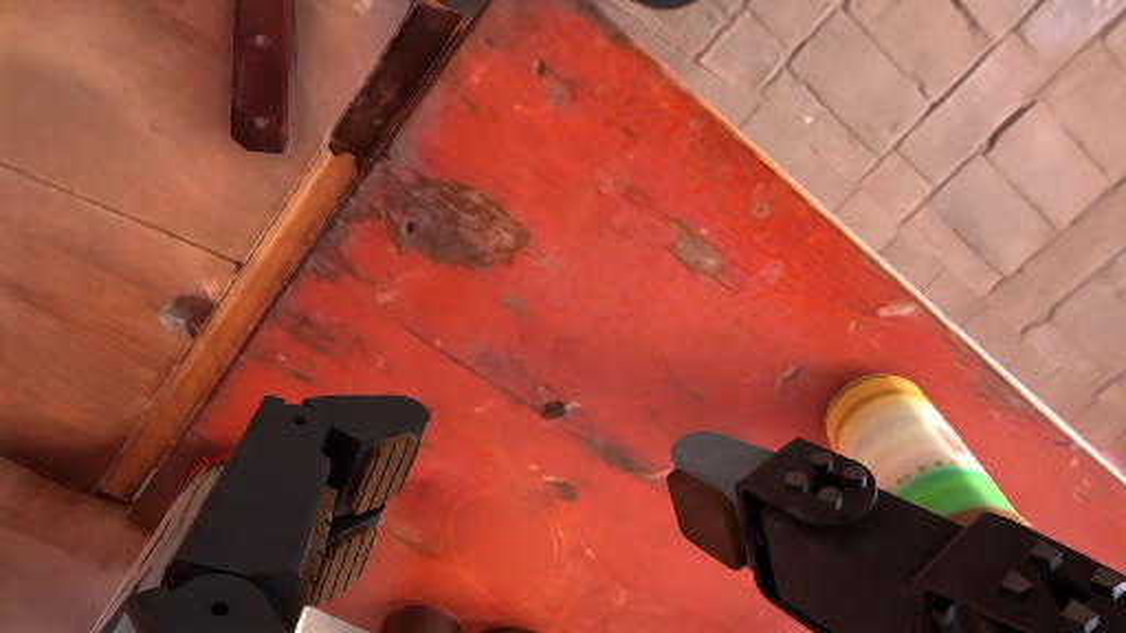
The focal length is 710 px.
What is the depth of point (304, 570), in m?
0.106
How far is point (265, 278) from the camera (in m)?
0.415
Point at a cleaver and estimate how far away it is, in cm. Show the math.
Position in the image: (276, 29)
Edge pixels: (231, 76), (296, 76)
Span in the image = 296 - 231 = 65 px
True span ~ 3.1 cm
Depth = focal length * true span / span in the image = 710 * 3.1 / 65 = 33.9 cm
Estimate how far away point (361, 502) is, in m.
0.144
